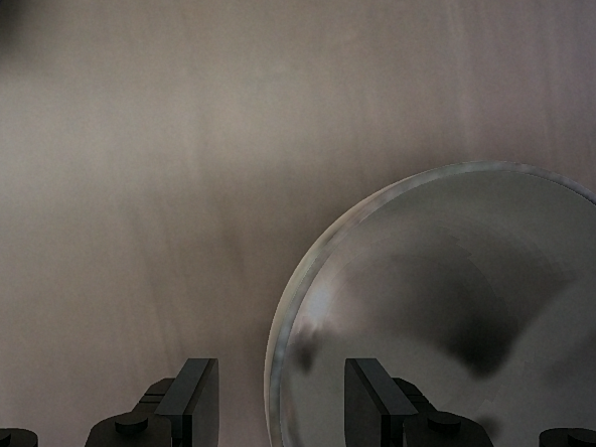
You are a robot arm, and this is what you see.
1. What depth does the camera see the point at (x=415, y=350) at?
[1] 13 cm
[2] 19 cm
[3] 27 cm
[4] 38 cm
2
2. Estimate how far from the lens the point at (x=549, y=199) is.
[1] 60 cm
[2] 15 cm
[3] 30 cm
2
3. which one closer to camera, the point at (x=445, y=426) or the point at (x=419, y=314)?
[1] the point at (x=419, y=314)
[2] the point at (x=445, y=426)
2
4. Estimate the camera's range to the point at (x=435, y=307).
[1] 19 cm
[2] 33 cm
1
